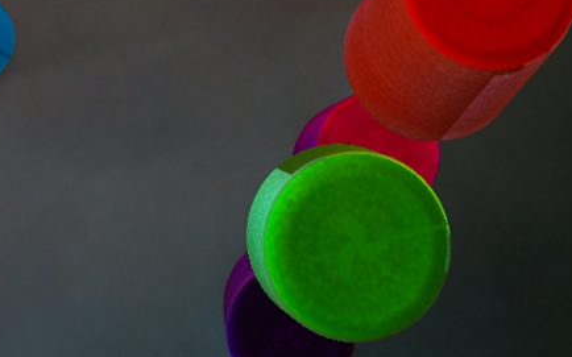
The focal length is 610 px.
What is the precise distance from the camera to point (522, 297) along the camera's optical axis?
0.33 m

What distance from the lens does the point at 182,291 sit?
337 mm

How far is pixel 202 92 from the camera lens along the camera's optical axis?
0.34 m

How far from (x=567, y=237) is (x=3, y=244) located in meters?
0.31

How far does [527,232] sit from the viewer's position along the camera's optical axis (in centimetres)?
33.5

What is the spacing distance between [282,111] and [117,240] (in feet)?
0.38

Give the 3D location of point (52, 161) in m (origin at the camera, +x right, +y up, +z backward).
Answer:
(-0.131, 0.010, -0.343)

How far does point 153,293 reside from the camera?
337mm

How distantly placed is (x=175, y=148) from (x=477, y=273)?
0.18 meters

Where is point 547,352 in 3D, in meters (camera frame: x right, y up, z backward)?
(0.140, -0.093, -0.331)

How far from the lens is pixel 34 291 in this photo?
1.112 ft

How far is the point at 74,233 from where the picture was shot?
13.40 inches

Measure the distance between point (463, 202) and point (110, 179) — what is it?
19.6cm

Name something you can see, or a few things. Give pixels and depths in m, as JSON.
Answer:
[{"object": "green plastic cup", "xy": [373, 212], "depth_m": 0.171}, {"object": "red plastic cup", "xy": [431, 30], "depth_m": 0.174}]

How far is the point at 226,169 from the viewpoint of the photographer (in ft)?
1.12
